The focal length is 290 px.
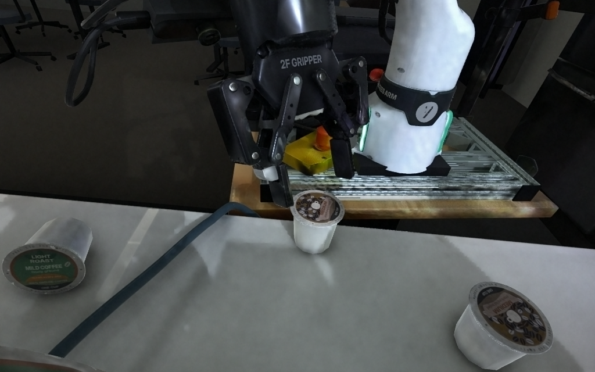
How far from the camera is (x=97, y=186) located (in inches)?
64.42

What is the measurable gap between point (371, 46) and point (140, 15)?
49.9 centimetres

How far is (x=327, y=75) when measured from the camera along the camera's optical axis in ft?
0.748

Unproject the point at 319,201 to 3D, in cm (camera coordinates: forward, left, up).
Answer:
(27.1, -2.0, -1.5)

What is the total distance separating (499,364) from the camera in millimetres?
200

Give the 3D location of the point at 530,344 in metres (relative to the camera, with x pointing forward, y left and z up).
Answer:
(0.180, -0.145, -0.099)

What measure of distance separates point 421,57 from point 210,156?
5.677 ft

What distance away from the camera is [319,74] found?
0.223m

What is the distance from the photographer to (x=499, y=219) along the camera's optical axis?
165.9cm

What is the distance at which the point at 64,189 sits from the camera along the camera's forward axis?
5.240ft

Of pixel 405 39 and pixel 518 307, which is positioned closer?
pixel 518 307

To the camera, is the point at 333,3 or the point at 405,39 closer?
the point at 333,3

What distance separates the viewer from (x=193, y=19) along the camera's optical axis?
0.239m

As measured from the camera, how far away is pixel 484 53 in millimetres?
687

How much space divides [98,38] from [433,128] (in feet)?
1.504

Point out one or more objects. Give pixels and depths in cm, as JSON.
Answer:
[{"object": "blue cable", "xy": [59, 349], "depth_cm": 16.7}, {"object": "white coffee pod", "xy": [312, 224], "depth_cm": 24.9}]

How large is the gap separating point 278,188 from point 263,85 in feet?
0.259

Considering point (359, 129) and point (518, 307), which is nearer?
point (518, 307)
